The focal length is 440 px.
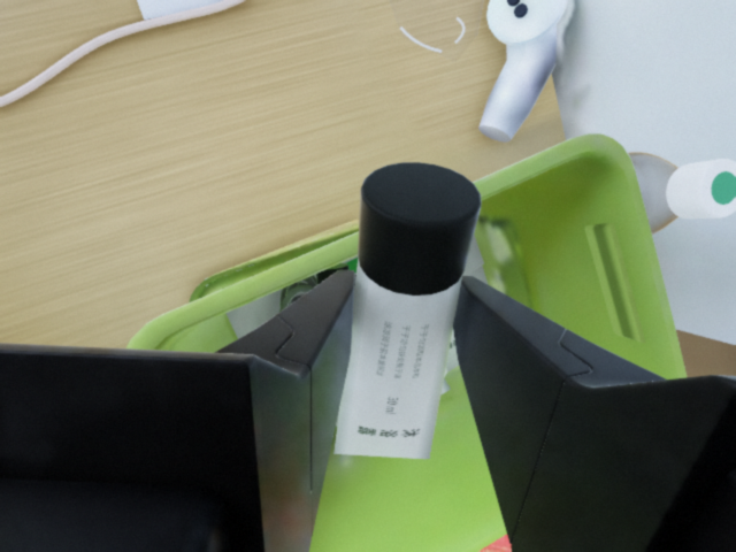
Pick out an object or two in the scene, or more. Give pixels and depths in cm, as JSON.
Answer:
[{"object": "pink charging cable", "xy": [84, 48], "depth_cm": 29.6}, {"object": "white handheld gadget", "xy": [516, 99], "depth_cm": 34.3}]

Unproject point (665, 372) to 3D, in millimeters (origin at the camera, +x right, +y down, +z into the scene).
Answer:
(173, 56, 253)

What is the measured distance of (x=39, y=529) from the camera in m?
0.037

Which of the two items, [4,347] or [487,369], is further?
[487,369]

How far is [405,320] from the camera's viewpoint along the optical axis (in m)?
0.097

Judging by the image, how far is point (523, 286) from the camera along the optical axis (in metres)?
0.339

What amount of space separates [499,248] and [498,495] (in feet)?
0.932

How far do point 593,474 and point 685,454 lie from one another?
15mm

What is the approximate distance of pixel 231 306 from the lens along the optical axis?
183mm

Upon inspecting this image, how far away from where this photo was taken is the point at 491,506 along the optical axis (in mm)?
243

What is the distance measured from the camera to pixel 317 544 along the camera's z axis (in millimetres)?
260

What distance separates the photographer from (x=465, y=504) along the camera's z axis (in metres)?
0.250

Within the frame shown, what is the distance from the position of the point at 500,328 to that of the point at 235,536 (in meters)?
0.054

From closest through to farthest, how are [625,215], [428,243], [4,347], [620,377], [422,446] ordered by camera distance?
[4,347]
[620,377]
[428,243]
[422,446]
[625,215]

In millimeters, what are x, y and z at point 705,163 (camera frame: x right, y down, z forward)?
(167, -55, 215)

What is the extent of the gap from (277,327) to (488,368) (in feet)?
0.137

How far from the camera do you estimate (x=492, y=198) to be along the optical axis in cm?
32.1

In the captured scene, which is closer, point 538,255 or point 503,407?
point 503,407
